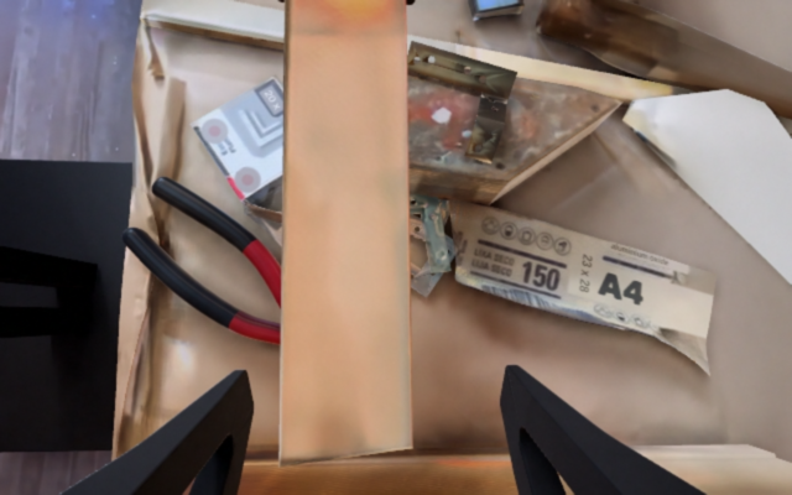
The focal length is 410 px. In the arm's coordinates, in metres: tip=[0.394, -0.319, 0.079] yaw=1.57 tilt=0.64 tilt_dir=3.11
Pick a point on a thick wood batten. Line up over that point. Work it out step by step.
Thick wood batten: at (327, 197)
Going straight down, the gripper lands at: (376, 371)
Offset right in the picture ≈ -0.017 m
Offset up in the picture ≈ 0.059 m
Picture right, in the arm's axes = (cos(yaw), sin(yaw)) = (cos(1.57), sin(1.57)) = (0.001, 1.000)
Picture up, in the arm's axes = (-sin(yaw), cos(yaw)) = (-1.000, 0.001)
Move = offset right × picture right + offset up × picture up = -0.017 × (0.001, 1.000) + 0.059 × (-1.000, 0.001) = (-0.059, -0.017) m
Goal = tip + move = (0.394, -0.319) + (-0.059, -0.017) = (0.335, -0.336) m
Length of the move = √((-0.059)² + (-0.017)²) = 0.061 m
Lined up to begin with (within 0.02 m)? 0.061 ≥ 0.02, so no
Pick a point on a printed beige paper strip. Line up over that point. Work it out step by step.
Printed beige paper strip: at (582, 288)
Going straight down, the gripper lands at: (376, 371)
Offset right in the picture ≈ 0.132 m
Offset up in the picture ≈ 0.033 m
Picture right, in the arm's axes = (cos(yaw), sin(yaw)) = (cos(1.57), sin(1.57)) = (0.001, 1.000)
Picture up, in the arm's axes = (-sin(yaw), cos(yaw)) = (-1.000, 0.001)
Move = offset right × picture right + offset up × picture up = 0.132 × (0.001, 1.000) + 0.033 × (-1.000, 0.001) = (-0.033, 0.132) m
Goal = tip + move = (0.394, -0.319) + (-0.033, 0.132) = (0.361, -0.187) m
Length of the move = √((-0.033)² + 0.132²) = 0.136 m
Lined up to begin with (within 0.02 m)? 0.136 ≥ 0.02, so no
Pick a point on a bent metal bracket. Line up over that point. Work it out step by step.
Bent metal bracket: at (446, 63)
Going straight down, the gripper lands at: (376, 371)
Offset right in the picture ≈ 0.042 m
Offset up in the picture ≈ 0.160 m
Picture right, in the arm's axes = (cos(yaw), sin(yaw)) = (cos(1.57), sin(1.57)) = (0.001, 1.000)
Picture up, in the arm's axes = (-sin(yaw), cos(yaw)) = (-1.000, 0.001)
Move = offset right × picture right + offset up × picture up = 0.042 × (0.001, 1.000) + 0.160 × (-1.000, 0.001) = (-0.160, 0.042) m
Goal = tip + move = (0.394, -0.319) + (-0.160, 0.042) = (0.234, -0.277) m
Length of the move = √((-0.160)² + 0.042²) = 0.165 m
Lined up to begin with (within 0.02 m)? 0.165 ≥ 0.02, so no
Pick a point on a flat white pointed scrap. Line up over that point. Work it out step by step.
Flat white pointed scrap: at (743, 156)
Going straight down, the gripper lands at: (376, 371)
Offset right in the picture ≈ 0.248 m
Offset up in the picture ≈ 0.121 m
Picture right, in the arm's axes = (cos(yaw), sin(yaw)) = (cos(1.57), sin(1.57)) = (0.001, 1.000)
Picture up, in the arm's axes = (-sin(yaw), cos(yaw)) = (-1.000, 0.001)
Move = offset right × picture right + offset up × picture up = 0.248 × (0.001, 1.000) + 0.121 × (-1.000, 0.001) = (-0.121, 0.248) m
Goal = tip + move = (0.394, -0.319) + (-0.121, 0.248) = (0.273, -0.071) m
Length of the move = √((-0.121)² + 0.248²) = 0.276 m
Lined up to begin with (within 0.02 m)? 0.276 ≥ 0.02, so no
